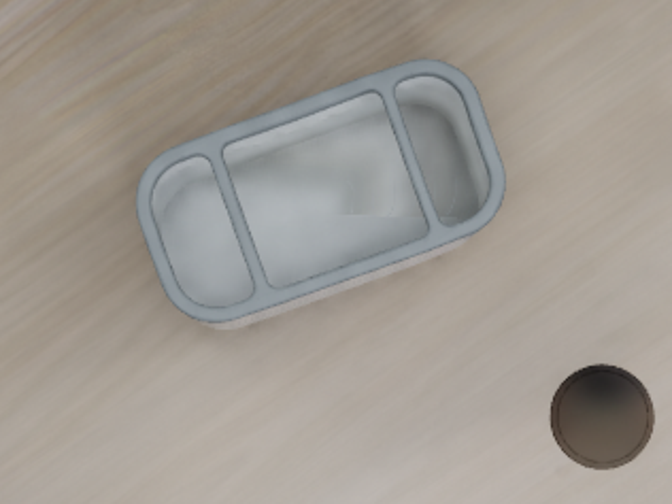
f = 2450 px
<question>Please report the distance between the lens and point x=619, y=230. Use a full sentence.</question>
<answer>Point x=619, y=230 sits 1.14 m from the camera.</answer>
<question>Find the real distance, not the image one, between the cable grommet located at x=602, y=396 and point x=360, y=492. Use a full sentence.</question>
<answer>Taking depth into account, the cable grommet located at x=602, y=396 and point x=360, y=492 are 0.12 m apart.</answer>
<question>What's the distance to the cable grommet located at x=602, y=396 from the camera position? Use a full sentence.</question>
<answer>From the lens, the cable grommet located at x=602, y=396 is about 1.13 m away.</answer>
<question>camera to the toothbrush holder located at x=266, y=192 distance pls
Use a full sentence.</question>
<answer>The distance between the lens and the toothbrush holder located at x=266, y=192 is 1.13 m.</answer>
